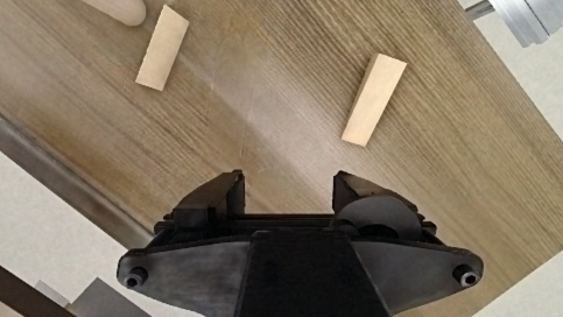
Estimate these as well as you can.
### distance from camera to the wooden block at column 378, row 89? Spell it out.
two hundred twenty-seven millimetres

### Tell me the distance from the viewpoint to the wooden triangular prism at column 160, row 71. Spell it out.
two hundred twenty-five millimetres

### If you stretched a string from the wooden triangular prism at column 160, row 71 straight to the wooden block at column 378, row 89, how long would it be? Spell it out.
two hundred seventeen millimetres

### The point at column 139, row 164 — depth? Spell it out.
two hundred fifty-four millimetres

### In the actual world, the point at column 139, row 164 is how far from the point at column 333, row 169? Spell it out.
two hundred nineteen millimetres

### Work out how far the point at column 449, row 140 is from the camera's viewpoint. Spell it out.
two hundred fifty-five millimetres

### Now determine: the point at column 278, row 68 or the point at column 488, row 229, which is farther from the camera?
the point at column 488, row 229

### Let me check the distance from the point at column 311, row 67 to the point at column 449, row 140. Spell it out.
one hundred seventy-three millimetres

